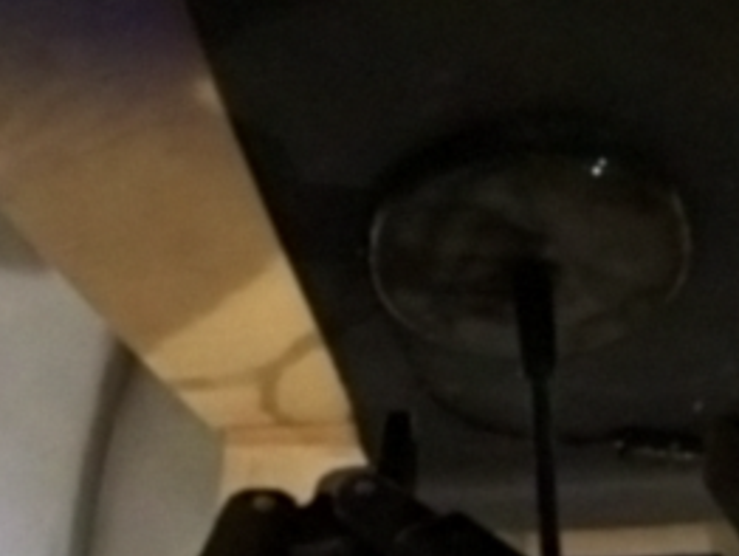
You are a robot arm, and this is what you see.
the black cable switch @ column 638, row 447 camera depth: 337 millimeters
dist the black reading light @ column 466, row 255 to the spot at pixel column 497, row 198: 31 millimeters
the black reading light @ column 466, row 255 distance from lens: 225 millimeters
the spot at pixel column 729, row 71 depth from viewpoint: 172 millimeters
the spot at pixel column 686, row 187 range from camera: 215 millimeters
